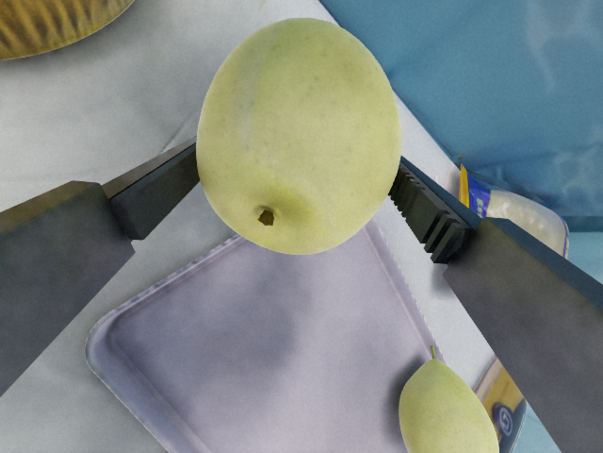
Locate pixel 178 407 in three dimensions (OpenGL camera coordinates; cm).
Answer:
(-7.9, -11.6, -13.5)

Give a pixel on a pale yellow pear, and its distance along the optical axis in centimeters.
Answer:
(331, 120), 4.9 centimeters

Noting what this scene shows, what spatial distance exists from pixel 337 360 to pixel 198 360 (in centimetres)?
11.7

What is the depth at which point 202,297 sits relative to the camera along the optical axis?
0.144 m

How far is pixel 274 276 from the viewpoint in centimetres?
16.8

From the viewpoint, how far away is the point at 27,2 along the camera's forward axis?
3.66 inches

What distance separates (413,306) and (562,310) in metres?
0.221

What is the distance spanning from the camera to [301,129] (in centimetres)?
4.8

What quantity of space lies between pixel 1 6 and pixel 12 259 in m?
0.143

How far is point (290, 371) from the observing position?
0.556 ft

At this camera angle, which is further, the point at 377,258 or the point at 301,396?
the point at 377,258

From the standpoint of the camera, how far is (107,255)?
0.152 feet

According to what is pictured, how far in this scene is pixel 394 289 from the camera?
0.745 ft

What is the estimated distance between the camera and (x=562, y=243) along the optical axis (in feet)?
0.925

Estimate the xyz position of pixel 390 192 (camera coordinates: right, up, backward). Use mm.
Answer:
(36, 14, -86)

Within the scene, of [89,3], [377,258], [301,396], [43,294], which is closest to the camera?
[43,294]

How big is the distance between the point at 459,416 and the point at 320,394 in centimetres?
11.1
